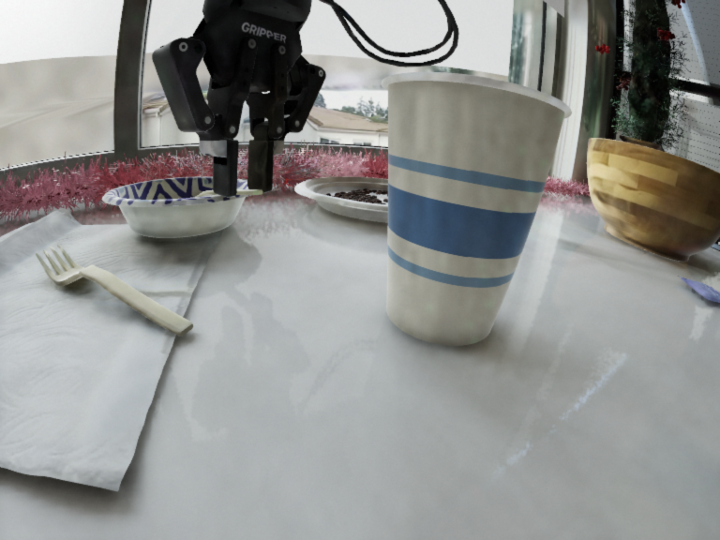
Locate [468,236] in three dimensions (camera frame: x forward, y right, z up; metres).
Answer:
(0.131, 0.043, 0.013)

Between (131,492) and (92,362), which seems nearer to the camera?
(131,492)

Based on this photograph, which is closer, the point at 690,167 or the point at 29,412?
the point at 29,412

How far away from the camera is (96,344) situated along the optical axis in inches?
4.81

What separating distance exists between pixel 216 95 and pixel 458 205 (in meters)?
0.169

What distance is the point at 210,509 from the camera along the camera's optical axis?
0.236 ft

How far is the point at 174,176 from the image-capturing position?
381 millimetres

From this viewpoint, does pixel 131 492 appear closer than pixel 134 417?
Yes

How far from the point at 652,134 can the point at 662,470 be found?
978mm

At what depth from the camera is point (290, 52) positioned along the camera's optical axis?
0.209 meters

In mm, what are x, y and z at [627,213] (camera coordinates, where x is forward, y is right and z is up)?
(395, 391, 83)

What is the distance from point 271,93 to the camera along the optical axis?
207 millimetres

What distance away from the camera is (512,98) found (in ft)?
0.341

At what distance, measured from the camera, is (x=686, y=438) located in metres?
0.091

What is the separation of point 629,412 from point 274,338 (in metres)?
0.167

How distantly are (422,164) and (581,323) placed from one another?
0.492 ft

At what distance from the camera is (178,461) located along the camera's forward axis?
84mm
